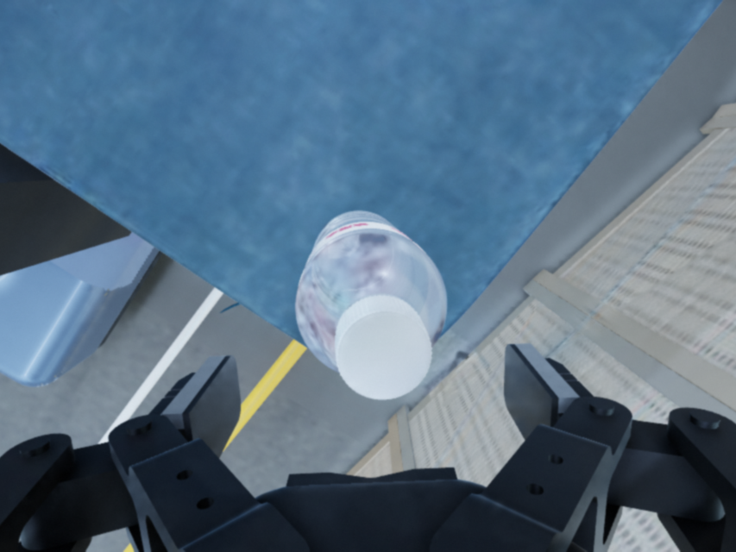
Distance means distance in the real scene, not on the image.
**From the point at (x=499, y=109), how far is the point at (x=719, y=144)? Round it.**
Looks like 91 centimetres.

**Which has the lower depth value, the point at (x=719, y=144) or the point at (x=499, y=109)?**
The point at (x=499, y=109) is nearer the lens.

**The point at (x=60, y=126) is how far from the camera? Round it.**
Somewhere near 33 centimetres.

**How far off is the point at (x=47, y=25) from whoever took this picture? Round it.**
Somewhere near 31 centimetres.

**Is the point at (x=347, y=504) nearer the camera than the point at (x=388, y=27), or is it the reverse?**
It looks like the point at (x=347, y=504) is nearer.

